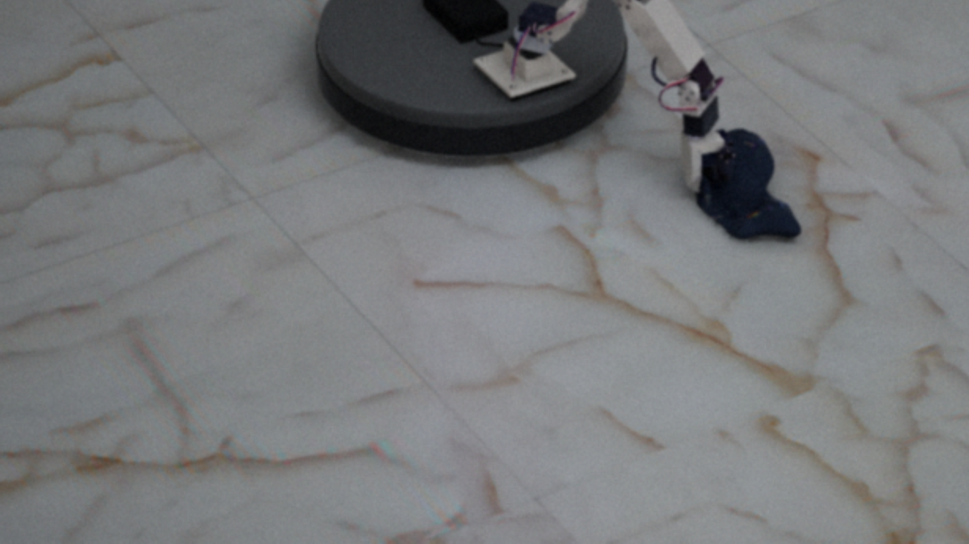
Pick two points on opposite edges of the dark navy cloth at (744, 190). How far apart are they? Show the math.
True size ≈ 8.6 cm
Endpoints: (700, 208), (770, 180)
Apparent size = √((770 − 700)² + (208 − 180)²) = 75 px
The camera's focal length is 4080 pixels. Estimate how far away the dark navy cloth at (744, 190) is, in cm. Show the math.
Depth = focal length × true size ÷ apparent size = 4080 × 8.6 ÷ 75 = 467.8 cm
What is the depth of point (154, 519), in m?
4.050
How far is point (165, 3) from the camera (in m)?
4.812
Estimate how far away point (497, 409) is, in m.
4.200
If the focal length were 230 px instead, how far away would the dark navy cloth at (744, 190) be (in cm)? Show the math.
Depth = focal length × true size ÷ apparent size = 230 × 8.6 ÷ 75 = 26.4 cm
